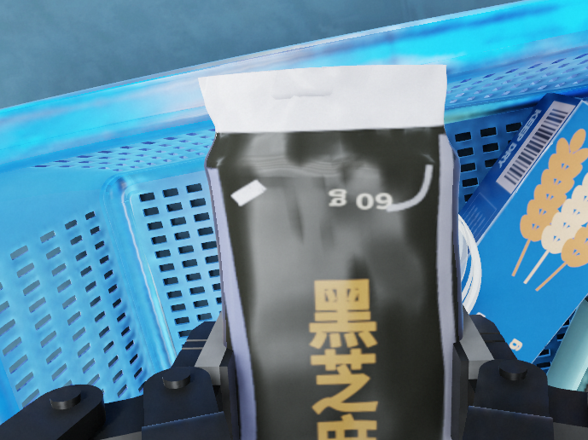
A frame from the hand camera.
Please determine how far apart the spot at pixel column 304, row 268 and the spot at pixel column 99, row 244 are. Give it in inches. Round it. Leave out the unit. 8
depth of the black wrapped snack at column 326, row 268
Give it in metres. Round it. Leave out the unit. 0.12
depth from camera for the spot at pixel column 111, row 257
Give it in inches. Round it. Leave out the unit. 11
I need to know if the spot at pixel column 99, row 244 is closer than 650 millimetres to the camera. yes
